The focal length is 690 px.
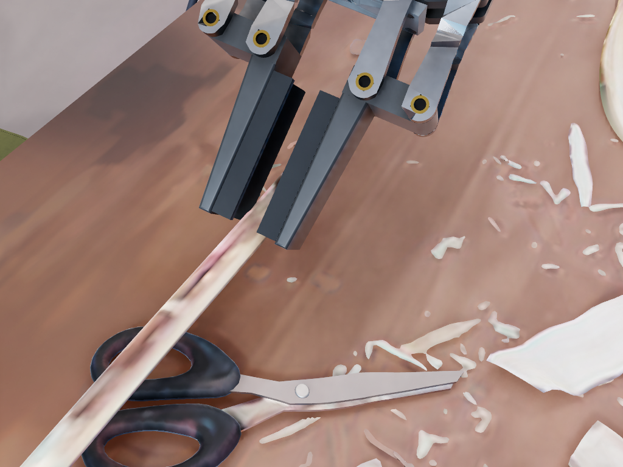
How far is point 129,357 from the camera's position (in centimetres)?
21.4

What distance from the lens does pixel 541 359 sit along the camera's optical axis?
276mm

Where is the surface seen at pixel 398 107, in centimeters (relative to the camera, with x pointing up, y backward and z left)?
(4.2, -23.0, -2.9)

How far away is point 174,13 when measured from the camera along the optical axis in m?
1.649

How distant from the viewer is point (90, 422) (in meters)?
0.199

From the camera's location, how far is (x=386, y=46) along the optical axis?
227mm

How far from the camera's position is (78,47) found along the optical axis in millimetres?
1546

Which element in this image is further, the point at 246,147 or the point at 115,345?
the point at 115,345

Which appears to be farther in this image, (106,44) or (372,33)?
(106,44)

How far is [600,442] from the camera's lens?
0.253 meters

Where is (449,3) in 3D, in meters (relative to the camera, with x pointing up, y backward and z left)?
(0.075, -0.225, -0.045)

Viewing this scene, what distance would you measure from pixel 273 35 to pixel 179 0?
1560mm

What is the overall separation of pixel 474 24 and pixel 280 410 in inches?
6.20

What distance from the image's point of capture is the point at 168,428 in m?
0.246

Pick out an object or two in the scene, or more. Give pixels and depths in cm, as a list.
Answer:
- thin white strip (579, 147): 35.8 cm
- black handled scissors (341, 393): 26.0 cm
- cream scrap (455, 327): 28.5 cm
- thin pale stick (173, 321): 22.5 cm

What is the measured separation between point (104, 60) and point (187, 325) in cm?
142.2

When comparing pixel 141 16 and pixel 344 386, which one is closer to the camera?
pixel 344 386

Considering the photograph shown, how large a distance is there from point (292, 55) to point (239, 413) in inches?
5.19
